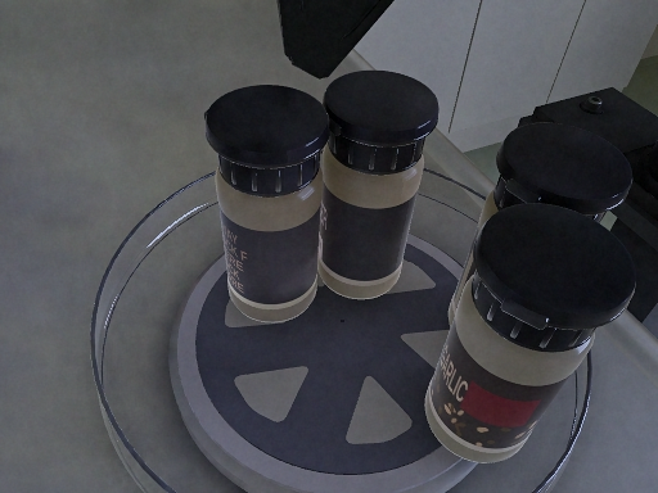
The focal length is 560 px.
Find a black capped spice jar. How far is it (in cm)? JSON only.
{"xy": [489, 396], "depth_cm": 17.6}
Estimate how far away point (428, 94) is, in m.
0.208
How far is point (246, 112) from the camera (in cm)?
19.3
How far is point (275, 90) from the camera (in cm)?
20.4
